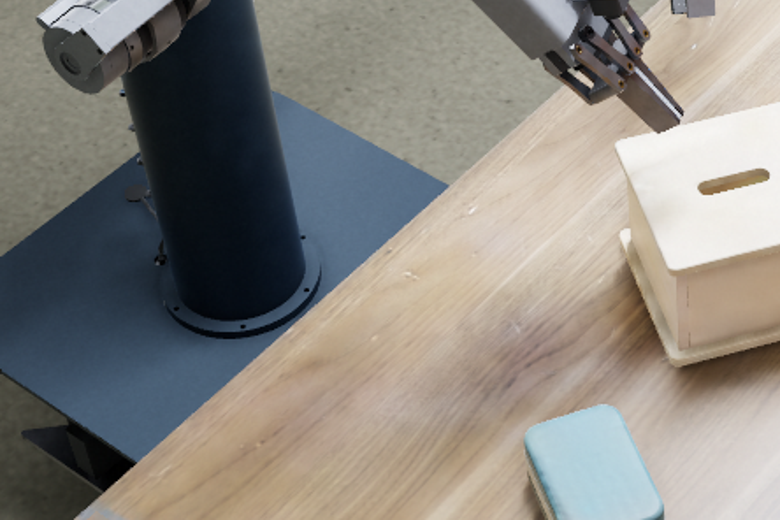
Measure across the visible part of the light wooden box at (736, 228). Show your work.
Real span ≈ 18.4 cm
Edges: (708, 119), (766, 344)
Span in the image = sqrt((766 - 708)^2 + (344 - 119)^2) = 232 px
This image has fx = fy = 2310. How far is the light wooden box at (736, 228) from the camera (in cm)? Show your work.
Distance = focal length * real span / span in the image = 2310 * 18.4 / 232 = 183.2 cm
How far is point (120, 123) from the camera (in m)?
3.318
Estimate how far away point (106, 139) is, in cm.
329.4
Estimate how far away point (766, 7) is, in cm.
211.2
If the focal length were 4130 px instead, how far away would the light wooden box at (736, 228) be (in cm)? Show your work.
Distance = focal length * real span / span in the image = 4130 * 18.4 / 232 = 327.6 cm
